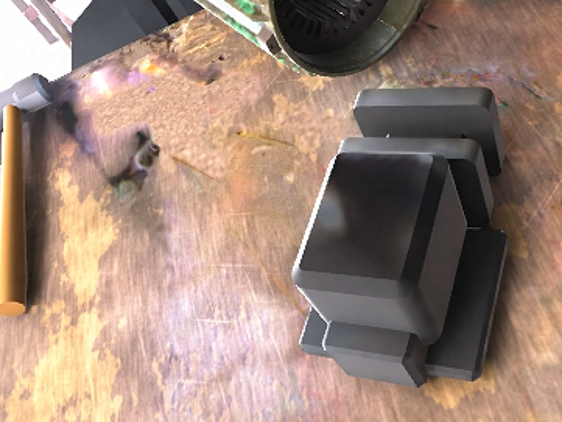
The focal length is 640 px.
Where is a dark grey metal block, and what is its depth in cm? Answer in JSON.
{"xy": [425, 290], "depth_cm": 36.9}
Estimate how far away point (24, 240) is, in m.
0.619
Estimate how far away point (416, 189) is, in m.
0.376
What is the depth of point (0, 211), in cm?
62.9
